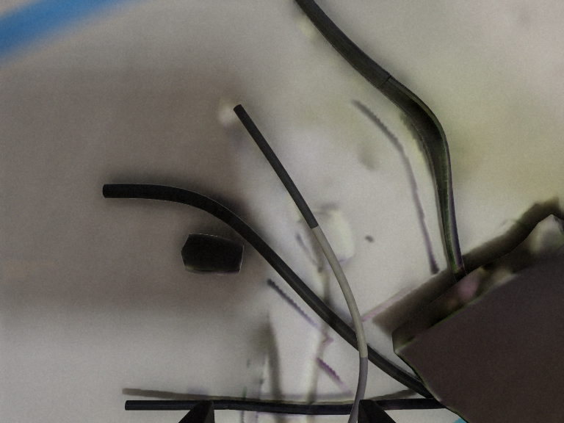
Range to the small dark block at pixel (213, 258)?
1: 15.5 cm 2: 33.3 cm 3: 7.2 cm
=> 1
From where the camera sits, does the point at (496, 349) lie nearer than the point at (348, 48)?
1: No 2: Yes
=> 1
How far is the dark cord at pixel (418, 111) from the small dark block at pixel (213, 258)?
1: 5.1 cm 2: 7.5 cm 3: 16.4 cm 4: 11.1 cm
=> 2
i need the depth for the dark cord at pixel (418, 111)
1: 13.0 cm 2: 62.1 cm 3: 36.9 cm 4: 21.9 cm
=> 1
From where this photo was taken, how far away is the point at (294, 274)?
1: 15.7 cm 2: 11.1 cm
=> 1
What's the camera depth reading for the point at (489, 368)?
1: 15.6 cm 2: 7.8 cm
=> 1
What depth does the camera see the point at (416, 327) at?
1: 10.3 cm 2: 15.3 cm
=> 2
